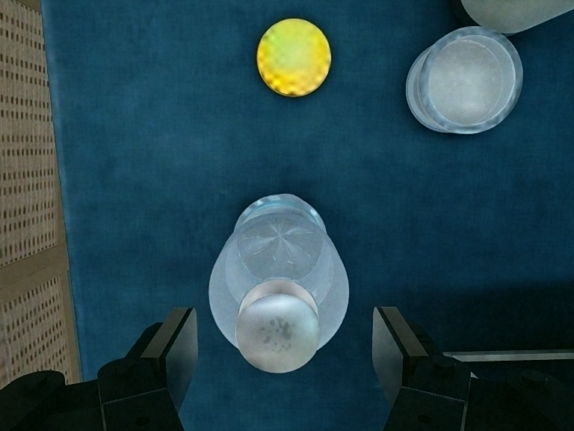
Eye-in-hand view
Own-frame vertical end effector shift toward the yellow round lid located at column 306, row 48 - Up
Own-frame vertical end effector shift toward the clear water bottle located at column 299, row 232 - Up
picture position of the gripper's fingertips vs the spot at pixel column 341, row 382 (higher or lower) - Higher
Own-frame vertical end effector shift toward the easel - Down
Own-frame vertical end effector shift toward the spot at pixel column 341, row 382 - Down
